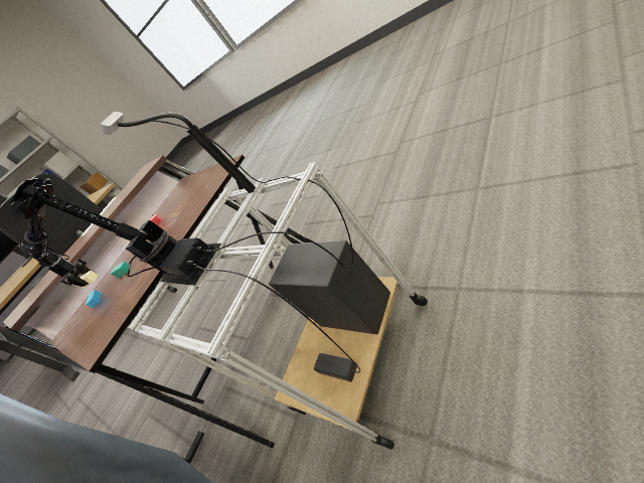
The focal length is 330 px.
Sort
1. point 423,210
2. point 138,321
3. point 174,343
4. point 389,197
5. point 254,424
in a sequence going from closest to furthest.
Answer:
point 174,343 < point 138,321 < point 254,424 < point 423,210 < point 389,197

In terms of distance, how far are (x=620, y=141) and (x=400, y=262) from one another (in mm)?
888

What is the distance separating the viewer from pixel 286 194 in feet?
8.05

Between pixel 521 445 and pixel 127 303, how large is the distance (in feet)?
3.67

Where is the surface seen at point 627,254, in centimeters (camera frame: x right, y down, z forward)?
(88.2, 3.6, 95.3)

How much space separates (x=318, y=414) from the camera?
3.305 ft

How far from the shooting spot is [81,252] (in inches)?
45.84

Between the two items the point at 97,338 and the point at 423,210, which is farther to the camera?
the point at 423,210

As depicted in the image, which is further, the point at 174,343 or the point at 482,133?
the point at 482,133

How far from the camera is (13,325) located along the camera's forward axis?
40.41 inches

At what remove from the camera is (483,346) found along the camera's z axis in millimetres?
1022

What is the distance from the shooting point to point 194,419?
1.55m

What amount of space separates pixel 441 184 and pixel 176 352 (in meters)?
1.77

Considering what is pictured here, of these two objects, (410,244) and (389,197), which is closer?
(410,244)

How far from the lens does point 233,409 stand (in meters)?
1.45

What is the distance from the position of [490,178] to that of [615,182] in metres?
0.41

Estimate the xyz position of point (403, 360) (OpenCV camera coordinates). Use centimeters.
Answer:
(28.0, 41.3, 114.3)

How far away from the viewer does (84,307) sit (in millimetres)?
1156

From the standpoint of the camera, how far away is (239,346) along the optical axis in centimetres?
168.6

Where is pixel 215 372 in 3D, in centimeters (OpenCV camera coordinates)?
(-53.7, 66.4, 166.9)

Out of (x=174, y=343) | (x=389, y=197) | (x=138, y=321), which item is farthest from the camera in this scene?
(x=389, y=197)

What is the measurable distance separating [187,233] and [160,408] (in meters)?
1.24

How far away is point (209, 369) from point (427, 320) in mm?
1026
